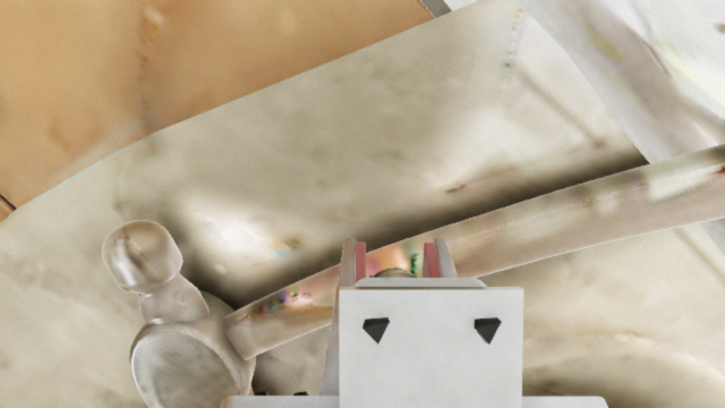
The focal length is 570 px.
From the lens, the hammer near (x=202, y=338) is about 23 cm away.
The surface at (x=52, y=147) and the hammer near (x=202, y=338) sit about 10 cm from each other.
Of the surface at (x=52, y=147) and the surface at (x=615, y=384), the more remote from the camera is the surface at (x=615, y=384).
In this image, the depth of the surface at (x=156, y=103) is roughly 24 cm.
